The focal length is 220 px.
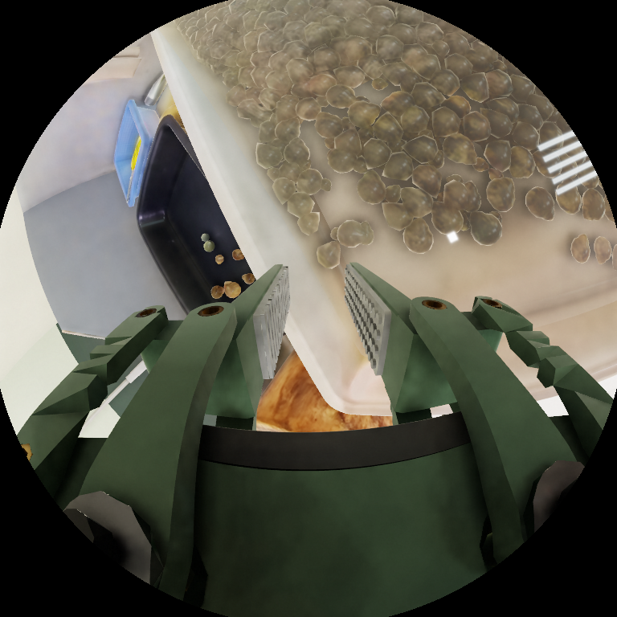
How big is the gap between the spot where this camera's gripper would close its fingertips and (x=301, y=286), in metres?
0.058

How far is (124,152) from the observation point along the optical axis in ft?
0.901

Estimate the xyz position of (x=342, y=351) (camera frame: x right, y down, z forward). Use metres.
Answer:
(0.032, 0.040, 0.202)

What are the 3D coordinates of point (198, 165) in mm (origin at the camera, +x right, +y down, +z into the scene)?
(-118, -153, 178)

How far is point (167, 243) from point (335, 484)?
0.442m

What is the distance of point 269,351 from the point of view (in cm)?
6.1

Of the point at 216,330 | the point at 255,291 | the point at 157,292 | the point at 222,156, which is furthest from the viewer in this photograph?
the point at 157,292

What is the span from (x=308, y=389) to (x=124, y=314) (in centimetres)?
60.8

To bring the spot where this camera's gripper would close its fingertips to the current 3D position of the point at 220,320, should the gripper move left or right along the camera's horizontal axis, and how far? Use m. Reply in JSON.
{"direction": "left", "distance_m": 0.022}

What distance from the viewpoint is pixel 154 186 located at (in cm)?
27.0

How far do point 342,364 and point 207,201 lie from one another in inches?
11.21

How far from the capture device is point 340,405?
7.19 inches

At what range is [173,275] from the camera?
335mm

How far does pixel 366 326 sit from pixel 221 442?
0.062 metres

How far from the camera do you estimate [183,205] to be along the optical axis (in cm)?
30.3

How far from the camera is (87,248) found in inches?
10.20

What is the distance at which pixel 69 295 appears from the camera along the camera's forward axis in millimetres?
220

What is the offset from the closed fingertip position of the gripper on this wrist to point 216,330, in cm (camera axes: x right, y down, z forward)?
(-2.1, 1.7, -8.3)

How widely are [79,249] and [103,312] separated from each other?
0.480ft

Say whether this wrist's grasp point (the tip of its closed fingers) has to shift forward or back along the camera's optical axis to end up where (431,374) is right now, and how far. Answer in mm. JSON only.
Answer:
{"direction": "back", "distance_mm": 75}

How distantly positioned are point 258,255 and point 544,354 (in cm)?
15.7

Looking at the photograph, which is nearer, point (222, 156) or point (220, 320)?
point (220, 320)

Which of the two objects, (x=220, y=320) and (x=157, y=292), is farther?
(x=157, y=292)

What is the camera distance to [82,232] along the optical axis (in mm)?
251

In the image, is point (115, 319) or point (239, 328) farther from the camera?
point (115, 319)

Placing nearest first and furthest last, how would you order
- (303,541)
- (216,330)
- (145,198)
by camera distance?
(303,541) → (216,330) → (145,198)

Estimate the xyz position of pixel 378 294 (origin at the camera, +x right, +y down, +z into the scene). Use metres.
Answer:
(0.022, -0.004, 0.067)
